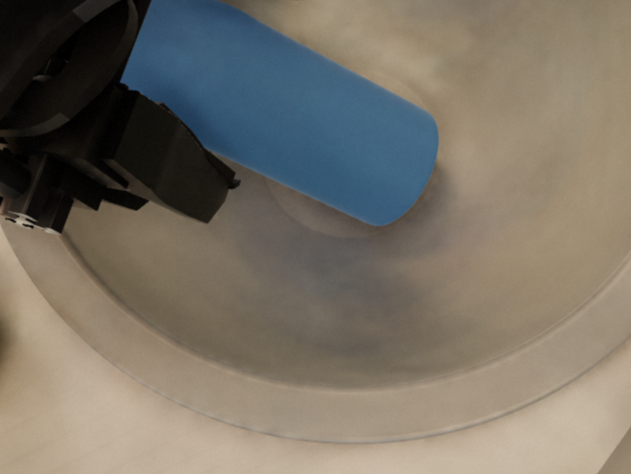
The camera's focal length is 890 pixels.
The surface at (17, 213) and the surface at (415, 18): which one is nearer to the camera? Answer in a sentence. The surface at (17, 213) is closest.
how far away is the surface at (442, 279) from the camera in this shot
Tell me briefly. Around 222 mm.
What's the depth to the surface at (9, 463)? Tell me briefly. Roughly 170 mm.
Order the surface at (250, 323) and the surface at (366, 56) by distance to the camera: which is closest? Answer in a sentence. It's the surface at (250, 323).
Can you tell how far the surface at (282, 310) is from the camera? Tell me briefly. About 218 mm.
